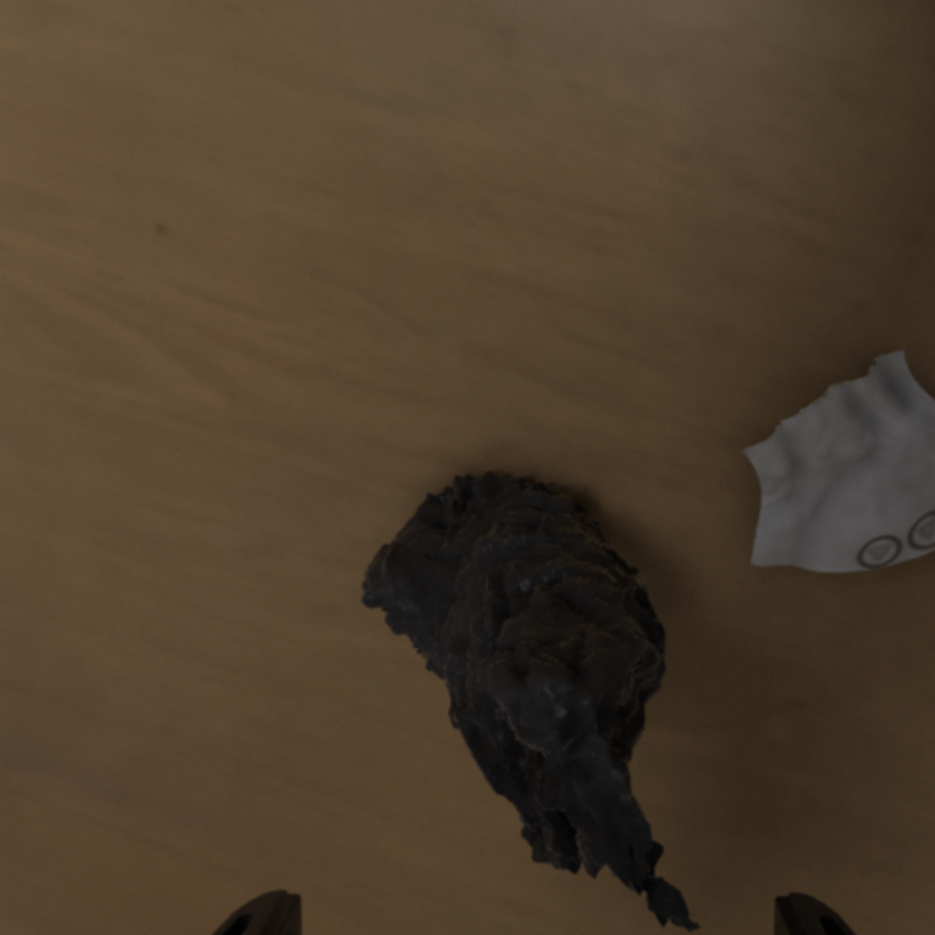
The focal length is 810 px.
<question>How far do I shift left or right to line up with pixel (817, 623)?</question>
<answer>12.1 cm right</answer>
<question>By how much should the gripper move forward to bring its tips level with pixel (817, 623)?</question>
<answer>around 21.2 cm</answer>
<question>Sideways move to line up with the white wrapper near (864, 493), please.</question>
<answer>11.9 cm right</answer>
<question>Distance from the end of the fingers to pixel (822, 843), please.</question>
<answer>around 30.8 cm</answer>
